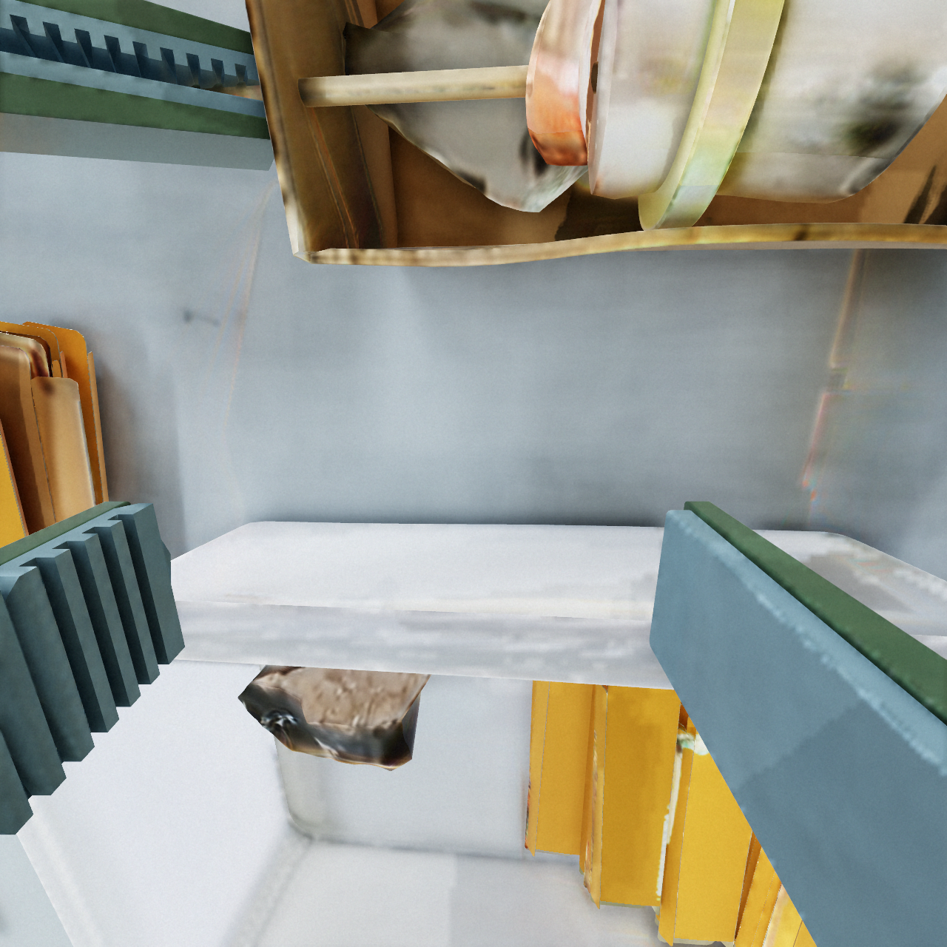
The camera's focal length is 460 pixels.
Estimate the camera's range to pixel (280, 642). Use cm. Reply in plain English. 10.5 cm or so.
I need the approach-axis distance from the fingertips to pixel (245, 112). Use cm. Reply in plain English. Around 4.7 cm forward.
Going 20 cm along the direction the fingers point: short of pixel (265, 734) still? Nope.
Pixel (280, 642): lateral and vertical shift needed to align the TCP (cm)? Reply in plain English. You'd go 3.5 cm left and 3.3 cm down.
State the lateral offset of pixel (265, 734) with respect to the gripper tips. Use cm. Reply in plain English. Approximately 9.9 cm left.
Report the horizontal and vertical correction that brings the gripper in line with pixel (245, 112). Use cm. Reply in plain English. Shift it 3.6 cm left and 7.6 cm up.
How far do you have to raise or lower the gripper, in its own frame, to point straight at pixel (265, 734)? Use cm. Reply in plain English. It's 16.6 cm down.
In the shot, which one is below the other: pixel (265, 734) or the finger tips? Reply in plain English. In the shot, pixel (265, 734) is below the finger tips.
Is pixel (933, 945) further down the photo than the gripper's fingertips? Yep.
